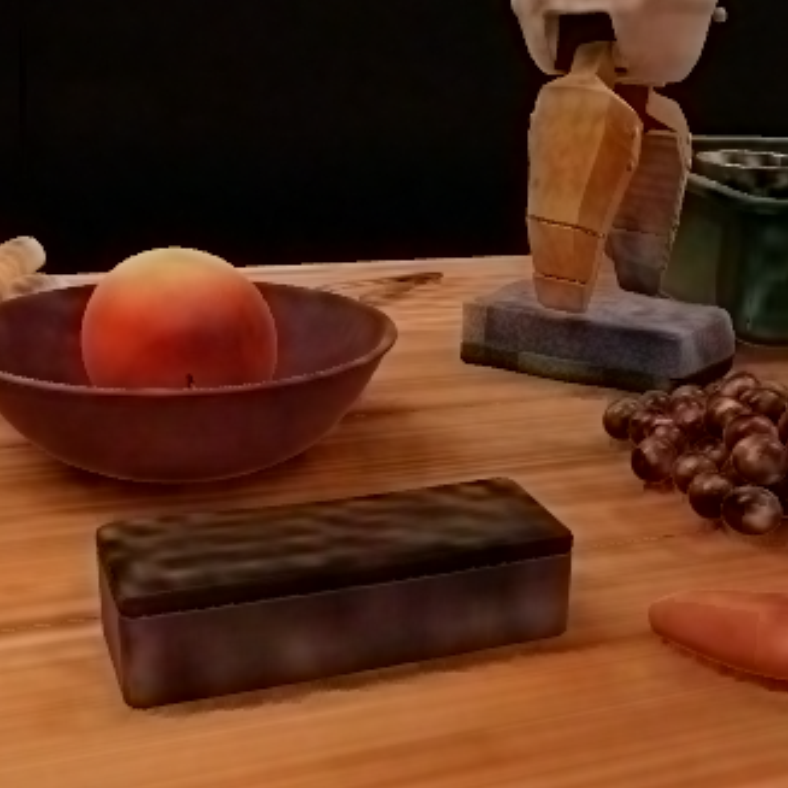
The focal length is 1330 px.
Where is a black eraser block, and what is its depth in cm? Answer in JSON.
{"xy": [244, 601], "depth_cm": 34.1}
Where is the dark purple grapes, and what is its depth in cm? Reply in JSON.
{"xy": [721, 461], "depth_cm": 50.1}
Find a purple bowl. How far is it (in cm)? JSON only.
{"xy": [155, 425], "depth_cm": 44.4}
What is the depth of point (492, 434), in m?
0.552
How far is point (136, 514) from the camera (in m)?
0.459
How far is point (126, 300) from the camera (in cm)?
48.0
